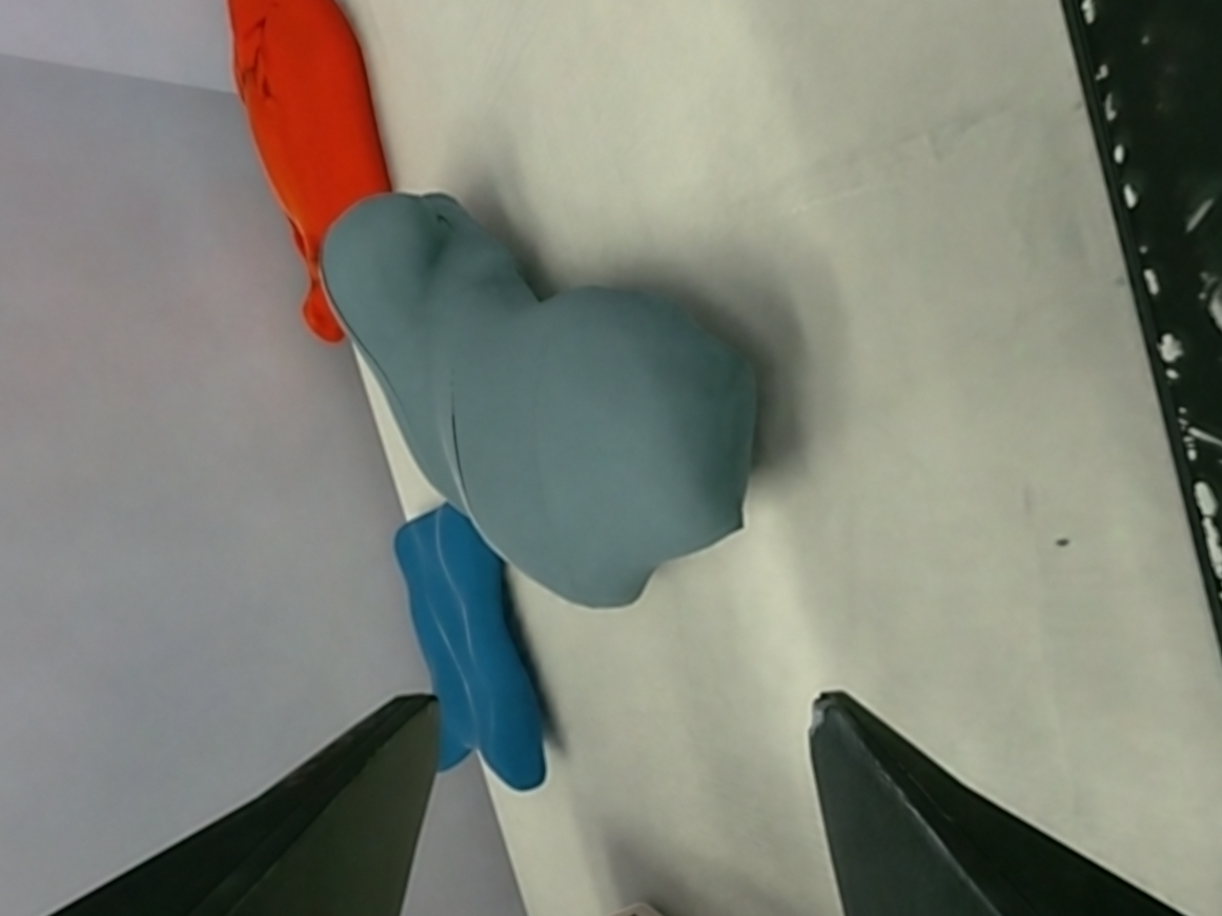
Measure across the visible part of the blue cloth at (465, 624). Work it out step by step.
Real size ≈ 23.8 cm
Edge pixels: (442, 503), (494, 772)
Size in the image = sqrt((494 - 442)^2 + (772 - 503)^2) = 274 px
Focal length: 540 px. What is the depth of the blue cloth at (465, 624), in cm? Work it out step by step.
Depth = focal length * real size / size in the image = 540 * 23.8 / 274 = 46.9 cm
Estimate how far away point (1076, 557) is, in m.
0.155
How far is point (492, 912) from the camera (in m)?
0.709
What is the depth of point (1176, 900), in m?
0.157
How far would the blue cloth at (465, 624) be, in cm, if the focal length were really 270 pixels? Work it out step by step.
Depth = focal length * real size / size in the image = 270 * 23.8 / 274 = 23.5 cm
